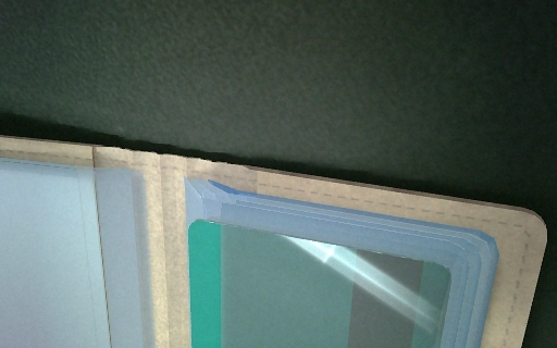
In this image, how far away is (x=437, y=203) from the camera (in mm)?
111

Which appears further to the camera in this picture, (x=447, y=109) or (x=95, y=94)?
(x=95, y=94)

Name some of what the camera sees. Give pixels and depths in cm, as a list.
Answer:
- teal card (208, 282): 12.5 cm

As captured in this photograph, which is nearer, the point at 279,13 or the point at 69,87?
the point at 279,13

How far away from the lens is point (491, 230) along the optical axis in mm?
110

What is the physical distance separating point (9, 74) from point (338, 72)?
0.259ft

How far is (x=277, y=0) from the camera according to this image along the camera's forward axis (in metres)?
0.11

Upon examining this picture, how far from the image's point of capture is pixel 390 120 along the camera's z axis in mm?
112

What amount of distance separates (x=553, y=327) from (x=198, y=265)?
0.245 ft

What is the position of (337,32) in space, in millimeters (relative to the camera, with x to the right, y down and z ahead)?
(11, -27, 109)

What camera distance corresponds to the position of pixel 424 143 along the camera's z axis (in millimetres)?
112

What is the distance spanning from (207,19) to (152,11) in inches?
0.48

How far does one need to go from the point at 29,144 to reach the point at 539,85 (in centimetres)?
10.9

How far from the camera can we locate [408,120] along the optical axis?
111 mm

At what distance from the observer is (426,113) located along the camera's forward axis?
11.0cm

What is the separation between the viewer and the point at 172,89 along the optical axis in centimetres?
12.4

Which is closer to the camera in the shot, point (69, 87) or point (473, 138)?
point (473, 138)

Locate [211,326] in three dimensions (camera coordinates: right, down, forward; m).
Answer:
(-0.015, 0.034, 0.129)
